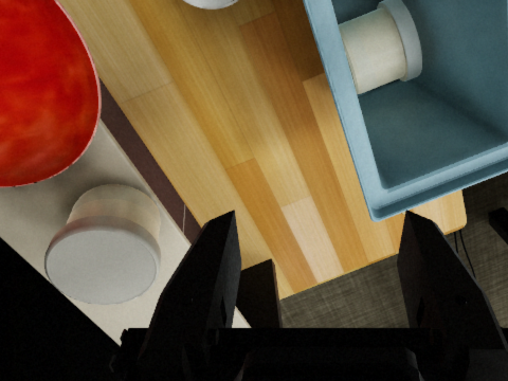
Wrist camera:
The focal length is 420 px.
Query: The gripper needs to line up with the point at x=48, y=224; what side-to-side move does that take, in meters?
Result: 0.131 meters to the left
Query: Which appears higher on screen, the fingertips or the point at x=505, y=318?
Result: The fingertips
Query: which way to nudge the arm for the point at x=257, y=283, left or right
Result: Left
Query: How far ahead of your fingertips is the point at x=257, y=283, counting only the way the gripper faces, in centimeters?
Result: 16.8 centimeters
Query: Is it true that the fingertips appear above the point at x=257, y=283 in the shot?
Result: Yes
